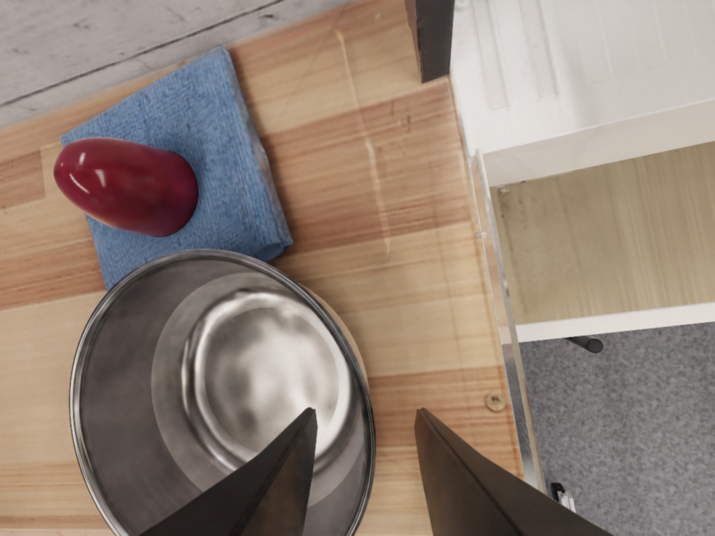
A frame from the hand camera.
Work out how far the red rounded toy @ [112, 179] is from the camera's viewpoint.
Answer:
12 centimeters
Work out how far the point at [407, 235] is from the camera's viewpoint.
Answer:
14 centimeters
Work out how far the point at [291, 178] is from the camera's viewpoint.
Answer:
15 centimeters
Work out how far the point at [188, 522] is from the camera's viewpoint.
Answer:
5 centimeters
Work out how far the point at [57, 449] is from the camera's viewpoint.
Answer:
18 centimeters
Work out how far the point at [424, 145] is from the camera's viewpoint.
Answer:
14 centimeters
